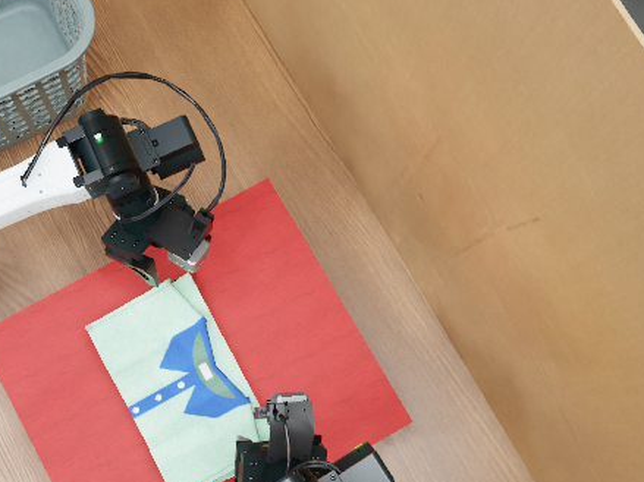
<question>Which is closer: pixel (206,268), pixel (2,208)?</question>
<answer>Pixel (2,208).</answer>
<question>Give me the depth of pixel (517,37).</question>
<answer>79.7 cm.</answer>
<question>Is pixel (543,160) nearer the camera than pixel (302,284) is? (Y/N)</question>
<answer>Y.</answer>
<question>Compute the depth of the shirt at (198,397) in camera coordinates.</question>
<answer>124.6 cm.</answer>
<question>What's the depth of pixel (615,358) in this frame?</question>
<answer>93.0 cm.</answer>
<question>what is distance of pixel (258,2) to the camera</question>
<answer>144.5 cm.</answer>
